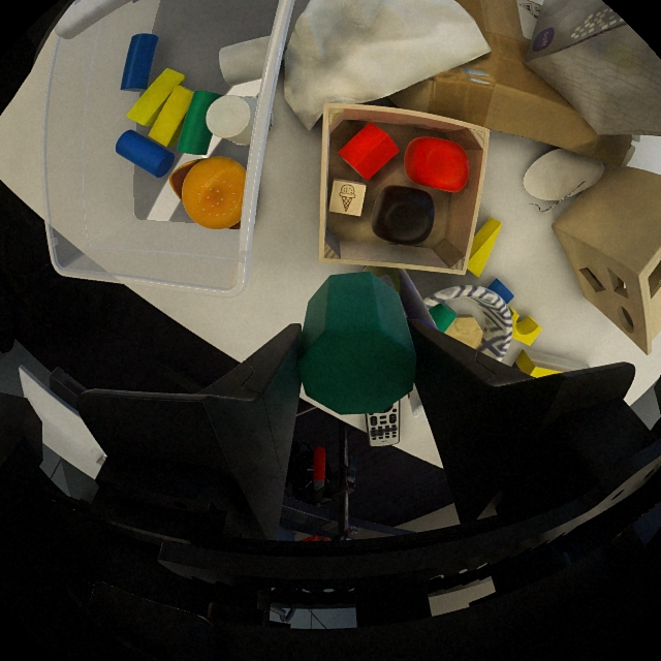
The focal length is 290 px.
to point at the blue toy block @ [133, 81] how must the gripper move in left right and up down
Just 18.9 centimetres left and 18.3 centimetres up.
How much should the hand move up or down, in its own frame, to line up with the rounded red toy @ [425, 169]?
Offset is 6.9 centimetres up.
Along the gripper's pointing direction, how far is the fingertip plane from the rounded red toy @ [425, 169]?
Roughly 14.4 centimetres.
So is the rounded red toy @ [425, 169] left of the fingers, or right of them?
Right for the rounded red toy @ [425, 169].
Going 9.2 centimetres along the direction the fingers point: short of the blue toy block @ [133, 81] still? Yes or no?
yes
